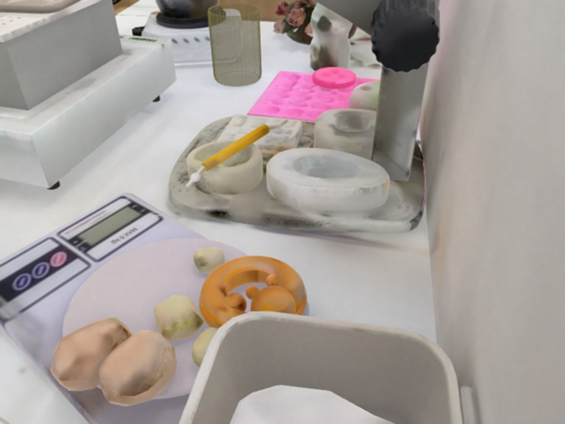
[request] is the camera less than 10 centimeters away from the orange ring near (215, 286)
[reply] No.
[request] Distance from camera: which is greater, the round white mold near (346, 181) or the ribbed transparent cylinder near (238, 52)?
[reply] ribbed transparent cylinder
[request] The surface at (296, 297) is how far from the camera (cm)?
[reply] 27.9
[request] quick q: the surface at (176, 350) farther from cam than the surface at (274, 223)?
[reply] No.
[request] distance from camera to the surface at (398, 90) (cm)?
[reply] 37.6
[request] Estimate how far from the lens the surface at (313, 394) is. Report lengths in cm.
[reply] 22.9
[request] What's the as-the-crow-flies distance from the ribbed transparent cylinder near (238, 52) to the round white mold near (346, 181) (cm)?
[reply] 29.1
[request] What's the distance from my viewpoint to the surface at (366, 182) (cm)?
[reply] 38.1
